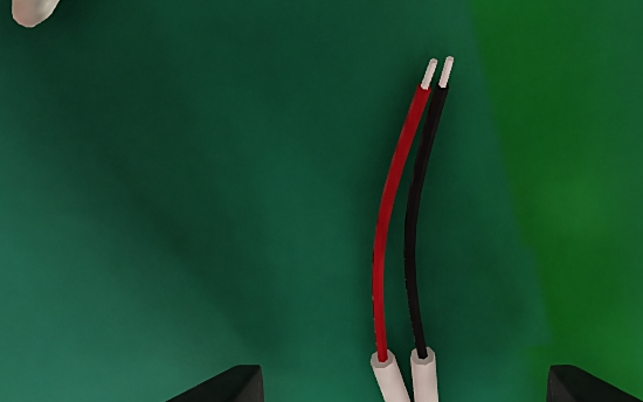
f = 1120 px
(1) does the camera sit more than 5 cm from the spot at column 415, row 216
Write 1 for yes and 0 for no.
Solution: 1
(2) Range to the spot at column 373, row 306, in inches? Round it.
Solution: 5
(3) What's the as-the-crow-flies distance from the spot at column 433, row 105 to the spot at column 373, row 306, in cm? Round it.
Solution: 3
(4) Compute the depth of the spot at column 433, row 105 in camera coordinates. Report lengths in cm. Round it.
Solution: 10
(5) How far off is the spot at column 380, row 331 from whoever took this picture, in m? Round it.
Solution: 0.12
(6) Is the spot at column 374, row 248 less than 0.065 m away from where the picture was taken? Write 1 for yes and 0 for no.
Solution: 0
